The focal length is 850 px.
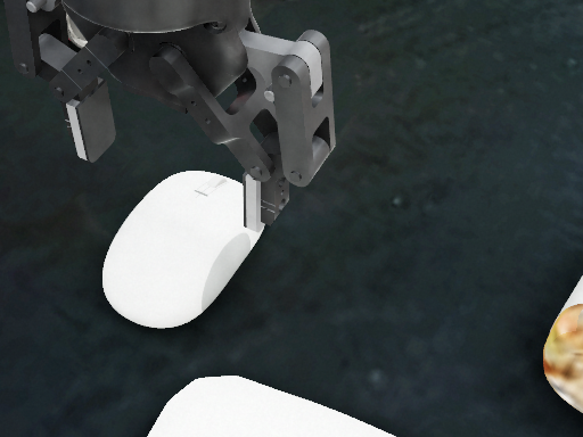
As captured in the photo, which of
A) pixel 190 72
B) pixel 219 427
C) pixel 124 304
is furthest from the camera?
pixel 124 304

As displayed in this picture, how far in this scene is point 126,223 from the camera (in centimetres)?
42.3

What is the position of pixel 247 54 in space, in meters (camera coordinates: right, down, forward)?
(-0.016, -0.062, 0.319)

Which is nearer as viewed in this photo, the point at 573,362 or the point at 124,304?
the point at 573,362

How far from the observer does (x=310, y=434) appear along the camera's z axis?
14.29 inches

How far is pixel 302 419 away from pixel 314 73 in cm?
15.1

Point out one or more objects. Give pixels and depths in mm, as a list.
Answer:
- white computer mouse [197, 241]: 412 mm

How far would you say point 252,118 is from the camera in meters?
0.345

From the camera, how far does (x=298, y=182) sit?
0.344 metres

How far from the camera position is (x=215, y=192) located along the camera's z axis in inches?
17.20

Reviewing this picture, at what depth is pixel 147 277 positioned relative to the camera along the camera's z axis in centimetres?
40.8

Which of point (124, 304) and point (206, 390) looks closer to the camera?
point (206, 390)

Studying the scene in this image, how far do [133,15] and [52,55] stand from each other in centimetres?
10.7

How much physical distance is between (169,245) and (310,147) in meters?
0.112

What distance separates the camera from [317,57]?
31.3cm

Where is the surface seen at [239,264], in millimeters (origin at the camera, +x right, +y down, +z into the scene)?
(-27, 24, 436)

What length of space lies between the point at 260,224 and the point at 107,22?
0.126 metres

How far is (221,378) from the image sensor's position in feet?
1.276
